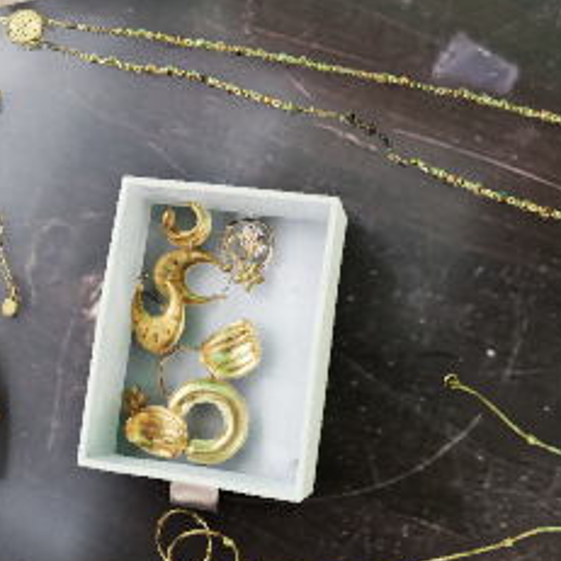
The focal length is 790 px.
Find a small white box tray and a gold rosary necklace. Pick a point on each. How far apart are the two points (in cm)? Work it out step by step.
Small white box tray: pixel (295, 304), depth ≈ 23.7 cm
Gold rosary necklace: pixel (23, 30), depth ≈ 25.8 cm
Difference in the image plane ≈ 14.0 cm
Depth difference = 25.8 − 23.7 = 2.1 cm
Total distance = √(difference in the image plane² + depth difference²) = √(14.0² + 2.1²) = 14.2 cm
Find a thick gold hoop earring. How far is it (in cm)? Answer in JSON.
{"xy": [207, 384], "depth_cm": 22.4}
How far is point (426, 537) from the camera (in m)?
0.224
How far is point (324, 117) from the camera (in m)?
0.251
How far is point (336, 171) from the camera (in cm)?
24.7
